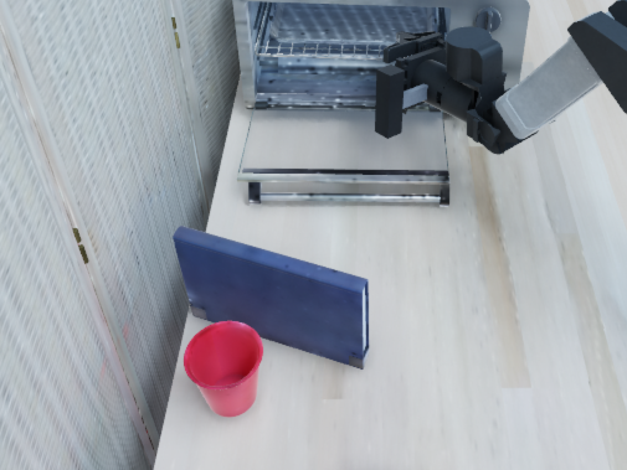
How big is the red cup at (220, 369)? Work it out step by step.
Physical span: about 9.3 cm
Endpoints: (214, 411), (228, 321)
Span in the image = sqrt((228 - 214)^2 + (411 - 321)^2) = 91 px
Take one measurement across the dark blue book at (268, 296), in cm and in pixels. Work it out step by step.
Physical span: about 21.8 cm
Endpoints: (181, 271), (368, 325)
Span in the image = sqrt((368 - 181)^2 + (325 - 271)^2) = 195 px
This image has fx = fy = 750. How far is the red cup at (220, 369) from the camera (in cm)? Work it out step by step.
Depth = focal length * physical span / span in the image = 750 * 9.3 / 91 = 76.6 cm
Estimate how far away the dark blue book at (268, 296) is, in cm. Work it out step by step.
Depth = focal length * physical span / span in the image = 750 * 21.8 / 195 = 83.8 cm
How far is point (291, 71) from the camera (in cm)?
117.2
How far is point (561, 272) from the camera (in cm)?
95.4
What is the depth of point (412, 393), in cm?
82.1
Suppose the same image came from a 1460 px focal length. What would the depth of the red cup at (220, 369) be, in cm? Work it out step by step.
Depth = focal length * physical span / span in the image = 1460 * 9.3 / 91 = 149.2 cm
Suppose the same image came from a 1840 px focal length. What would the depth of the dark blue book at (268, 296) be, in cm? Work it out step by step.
Depth = focal length * physical span / span in the image = 1840 * 21.8 / 195 = 205.7 cm
